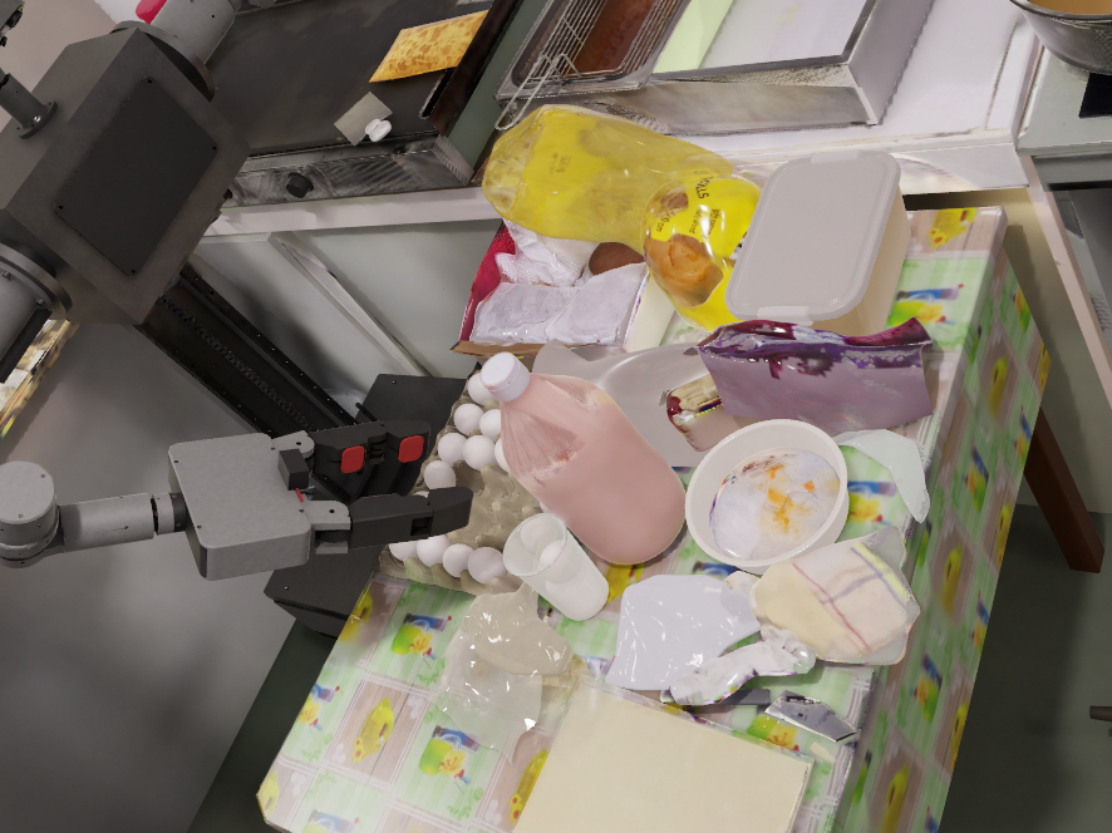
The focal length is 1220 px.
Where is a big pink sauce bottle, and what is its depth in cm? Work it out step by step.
Location: (620, 521)
Edge pixels: (548, 508), (633, 426)
Apparent span = √((633 - 548)² + (508 - 426)²) = 118 px
Physical span ≈ 12.7 cm
Depth = focal length × physical span / apparent span = 1220 × 12.7 / 118 = 131.3 cm
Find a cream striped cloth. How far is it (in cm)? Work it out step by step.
Location: (862, 578)
Edge pixels: (762, 636), (911, 588)
Apparent span = √((911 - 762)² + (636 - 588)²) = 157 px
Physical span ≈ 15.0 cm
Depth = focal length × physical span / apparent span = 1220 × 15.0 / 157 = 116.6 cm
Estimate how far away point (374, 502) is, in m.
1.29
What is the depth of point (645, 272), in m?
1.57
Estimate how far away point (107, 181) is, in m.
1.60
